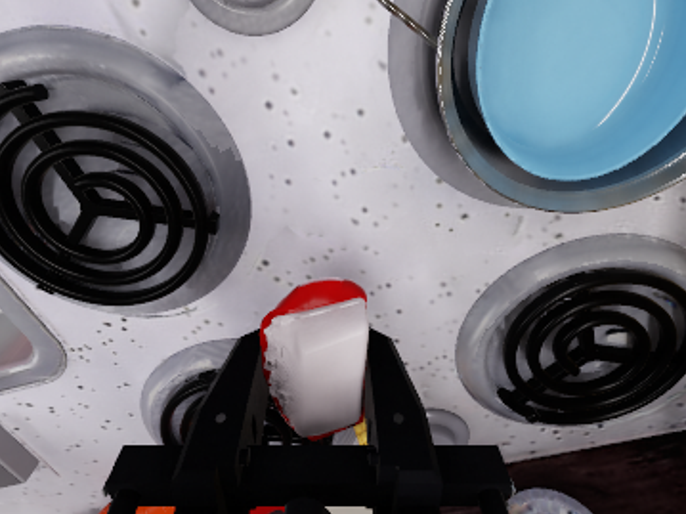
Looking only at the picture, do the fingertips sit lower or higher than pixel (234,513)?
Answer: The fingertips are higher in the picture.
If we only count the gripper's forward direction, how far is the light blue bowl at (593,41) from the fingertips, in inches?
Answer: It's 1.6 in.
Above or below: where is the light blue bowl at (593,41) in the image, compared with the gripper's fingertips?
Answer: The light blue bowl at (593,41) appears above the gripper's fingertips in the image.
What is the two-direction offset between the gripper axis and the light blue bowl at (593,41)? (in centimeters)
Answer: Go 9.3 cm to the right and 9.8 cm up.
